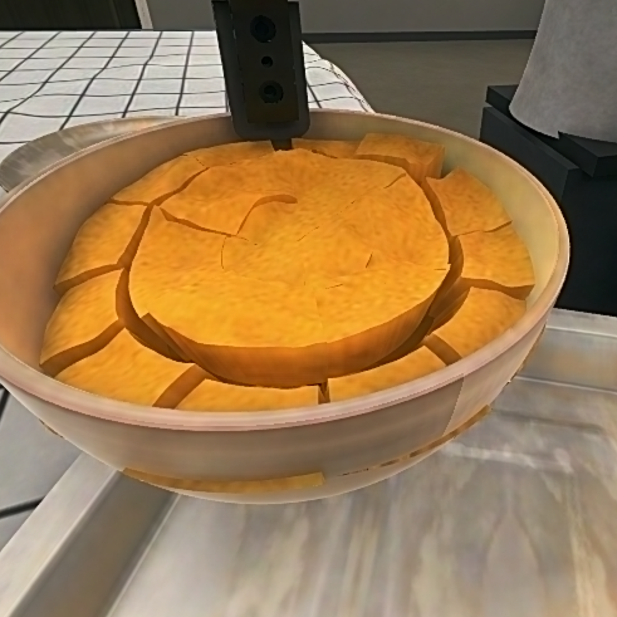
What's the length of the vector from the bowl at (x=52, y=201) to the point at (x=434, y=410) in centimetres?
9.7
Say which is nearer to the lens: the point at (x=434, y=410) or the point at (x=484, y=161).
point at (x=434, y=410)
Can you tell how far the bowl at (x=52, y=201) is from the camera in centimetres?
11.9
From the point at (x=23, y=196), how far is the point at (x=504, y=396) in centimetres?
14.3
Depth estimate for the point at (x=23, y=196), please. Use centimetres.
11.1
